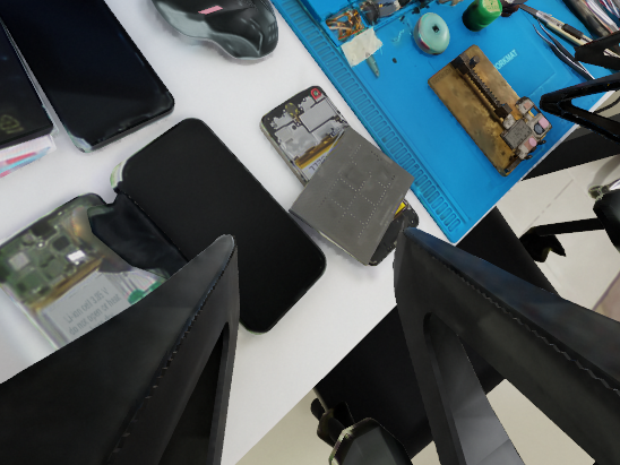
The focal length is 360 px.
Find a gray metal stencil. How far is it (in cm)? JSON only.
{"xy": [339, 188], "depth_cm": 29.5}
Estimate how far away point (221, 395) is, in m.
0.06
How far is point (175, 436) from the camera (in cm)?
5.8
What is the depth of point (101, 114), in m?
0.26
